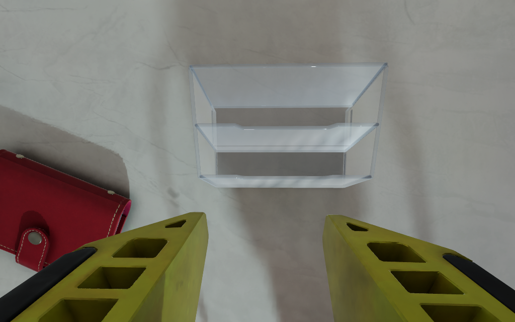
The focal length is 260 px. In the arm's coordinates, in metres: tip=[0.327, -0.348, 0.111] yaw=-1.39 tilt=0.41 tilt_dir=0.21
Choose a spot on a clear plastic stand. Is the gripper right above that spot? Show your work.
Clear plastic stand: pixel (291, 121)
Spot straight below the gripper: (264, 180)
Gap right in the picture ≈ 0.018 m
Gap up in the picture ≈ 0.037 m
Picture right, in the arm's axes = (cos(yaw), sin(yaw)) = (cos(-1.39), sin(-1.39)) = (0.180, -0.984)
Picture up, in the arm's axes = (-sin(yaw), cos(yaw)) = (0.984, 0.180)
Move = gap right · picture right + gap up · picture up = 0.018 · (0.180, -0.984) + 0.037 · (0.984, 0.180) = (0.040, -0.011) m
Goal = tip + move = (0.327, -0.348) + (0.040, -0.011) = (0.367, -0.359) m
Distance to move = √(0.040² + (-0.011)²) = 0.041 m
Lined up (within 0.02 m)? 0.041 ≥ 0.02, so no
